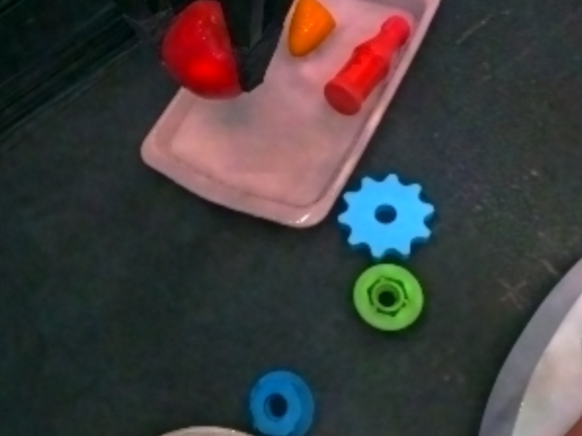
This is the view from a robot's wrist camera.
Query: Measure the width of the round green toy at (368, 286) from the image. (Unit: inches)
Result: ~1.3 inches
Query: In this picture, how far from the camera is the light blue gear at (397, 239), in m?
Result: ~0.208 metres
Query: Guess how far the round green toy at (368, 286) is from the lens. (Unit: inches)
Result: ~7.8 inches
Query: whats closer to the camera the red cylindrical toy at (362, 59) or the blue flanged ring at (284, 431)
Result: The blue flanged ring
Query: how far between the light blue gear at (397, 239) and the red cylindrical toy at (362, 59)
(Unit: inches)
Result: ~4.7 inches
